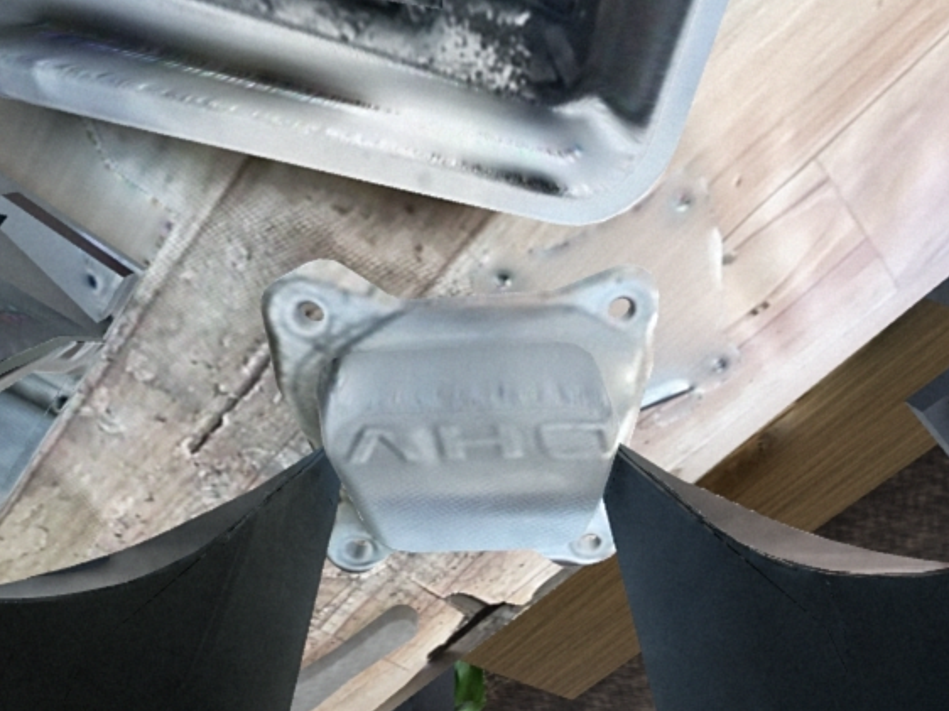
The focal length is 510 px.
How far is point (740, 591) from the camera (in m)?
0.075
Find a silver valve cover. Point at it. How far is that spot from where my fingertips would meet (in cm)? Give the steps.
Where the fingertips would meet: at (467, 439), depth ≈ 14.1 cm
Silver valve cover: at (482, 445), depth ≈ 12.2 cm
Forward = object depth − fingertip depth = 12.2 − 14.1 = -1.9 cm
Right of the fingertips ≈ 0.4 cm
Down from the fingertips ≈ 0.0 cm
Total distance = √(forward² + right² + down²) = √((-1.9)² + 0.4² + 0.0²) = 1.9 cm
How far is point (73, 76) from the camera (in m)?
0.136
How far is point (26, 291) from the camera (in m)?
0.202
